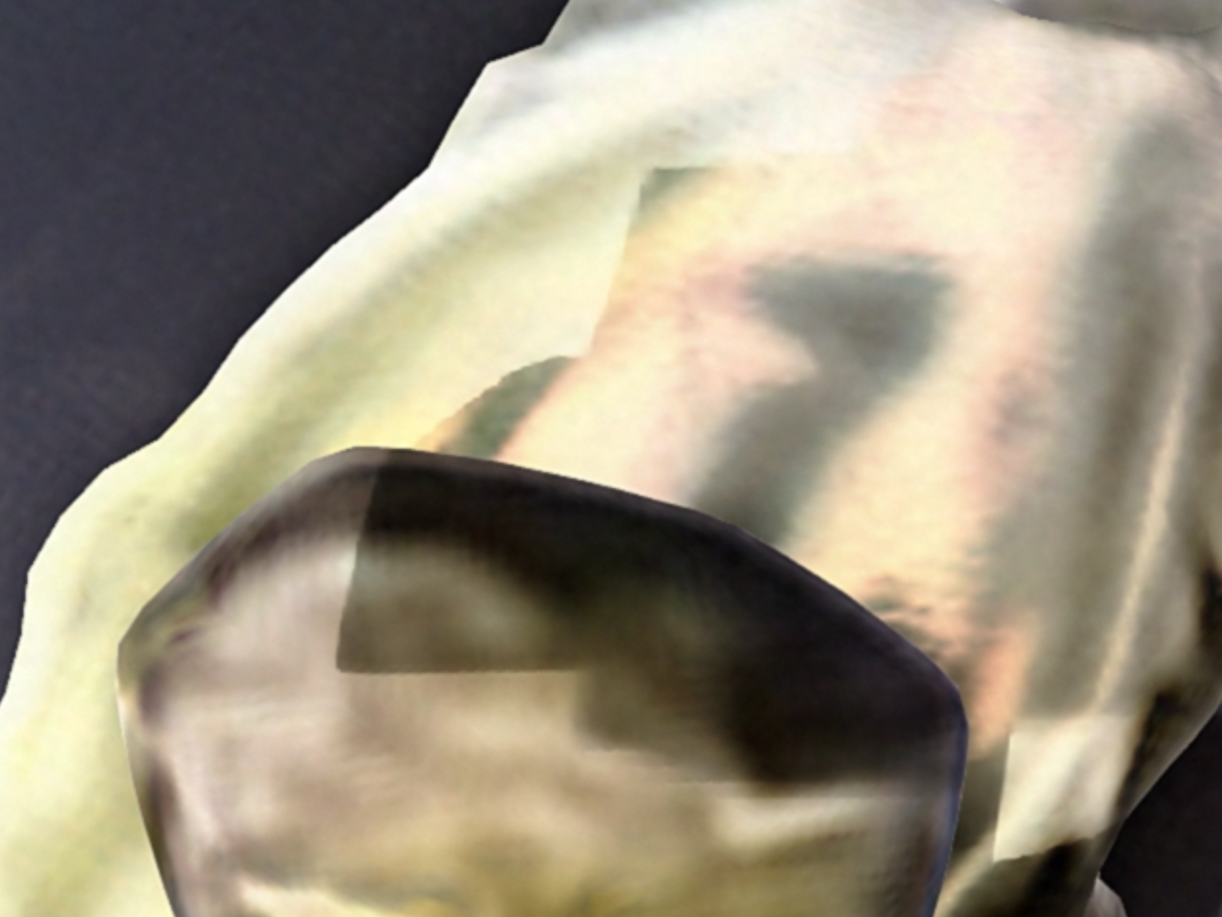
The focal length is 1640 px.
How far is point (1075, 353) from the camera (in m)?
0.11
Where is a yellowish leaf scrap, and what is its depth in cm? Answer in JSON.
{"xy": [416, 770], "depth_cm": 10.1}
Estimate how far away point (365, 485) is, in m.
0.10
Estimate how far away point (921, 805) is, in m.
0.10
